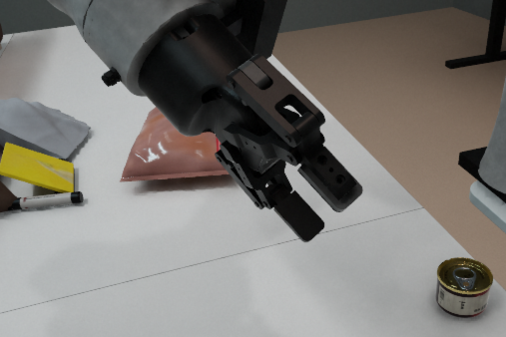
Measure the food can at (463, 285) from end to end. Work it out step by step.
Actual size ≈ 6.2 cm
Opposite edges: (461, 317), (466, 258)
Size in the image = √((466 - 461)² + (317 - 258)²) = 59 px
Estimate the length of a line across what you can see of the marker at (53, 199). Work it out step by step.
Actual size ≈ 9.7 cm
Opposite edges: (12, 204), (82, 196)
Size in the image = √((82 - 12)² + (204 - 196)²) = 70 px
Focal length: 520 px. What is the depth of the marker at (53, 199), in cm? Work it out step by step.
Distance = focal length · actual size / size in the image = 520 · 9.7 / 70 = 72.1 cm
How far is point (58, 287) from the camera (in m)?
0.59
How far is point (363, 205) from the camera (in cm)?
69.0
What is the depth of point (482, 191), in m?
0.71
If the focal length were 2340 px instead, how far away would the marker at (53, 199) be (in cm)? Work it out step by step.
Distance = focal length · actual size / size in the image = 2340 · 9.7 / 70 = 324.3 cm
